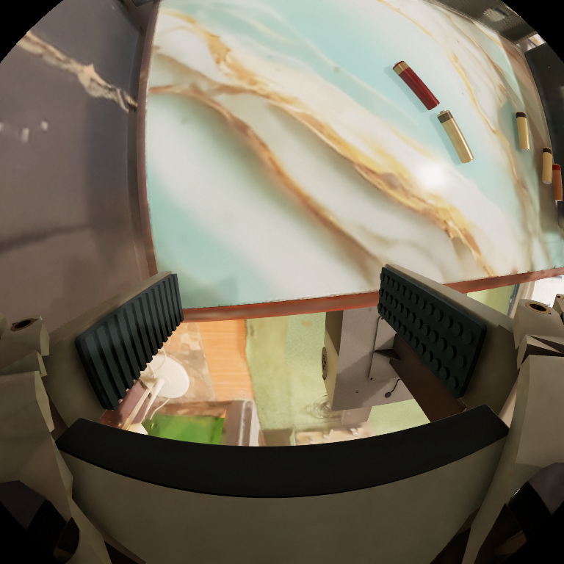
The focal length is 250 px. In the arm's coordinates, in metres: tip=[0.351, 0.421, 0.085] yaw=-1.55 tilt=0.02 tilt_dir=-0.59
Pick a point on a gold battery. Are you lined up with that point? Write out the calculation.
Gold battery: pixel (457, 144)
Going straight down, the gripper lands at: (277, 255)
Error right in the image: about 0.156 m
Error up in the image: about 0.098 m
Image right, in the arm's axes = (cos(yaw), sin(yaw)) = (cos(-1.55), sin(-1.55)) = (0.021, -1.000)
Image up, in the arm's axes = (-sin(yaw), cos(yaw)) = (1.000, 0.021)
Move = error right * image right + error up * image up = 0.156 * (0.021, -1.000) + 0.098 * (1.000, 0.021) = (0.101, -0.154) m
Target = tip + move = (0.351, 0.421) + (0.101, -0.154) = (0.452, 0.267) m
Distance to move = sqrt(0.101^2 + (-0.154)^2) = 0.184 m
Lined up (within 0.02 m)? 0.184 >= 0.02, so no
